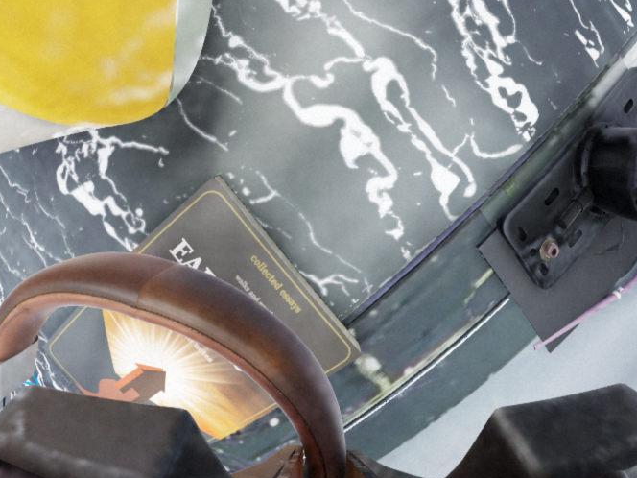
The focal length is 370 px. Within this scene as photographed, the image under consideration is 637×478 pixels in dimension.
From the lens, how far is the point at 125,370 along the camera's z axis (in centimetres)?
22.8

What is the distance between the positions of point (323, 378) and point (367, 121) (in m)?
0.153

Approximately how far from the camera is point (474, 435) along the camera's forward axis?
10.74 inches

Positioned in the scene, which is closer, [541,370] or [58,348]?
[58,348]

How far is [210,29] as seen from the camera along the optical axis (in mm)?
193

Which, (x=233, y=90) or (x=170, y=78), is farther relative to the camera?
(x=233, y=90)

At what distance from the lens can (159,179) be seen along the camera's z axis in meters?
0.214

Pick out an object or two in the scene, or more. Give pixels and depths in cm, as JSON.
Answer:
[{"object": "brown headphones", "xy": [209, 313], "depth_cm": 9.4}]

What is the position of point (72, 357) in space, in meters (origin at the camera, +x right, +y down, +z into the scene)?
(-0.189, 0.091, 0.226)

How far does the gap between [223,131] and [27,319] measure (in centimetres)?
15.2

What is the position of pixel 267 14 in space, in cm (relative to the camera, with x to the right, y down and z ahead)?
(-3.1, -13.7, 19.2)

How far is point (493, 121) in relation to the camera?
211 mm

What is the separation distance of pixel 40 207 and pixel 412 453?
1.185 ft

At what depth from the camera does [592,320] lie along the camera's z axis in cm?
25.0

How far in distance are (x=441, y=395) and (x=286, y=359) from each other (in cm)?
21.1

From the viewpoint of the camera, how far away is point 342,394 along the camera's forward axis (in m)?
0.258

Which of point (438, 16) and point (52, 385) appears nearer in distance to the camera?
point (438, 16)

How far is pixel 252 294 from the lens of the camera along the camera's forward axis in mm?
216
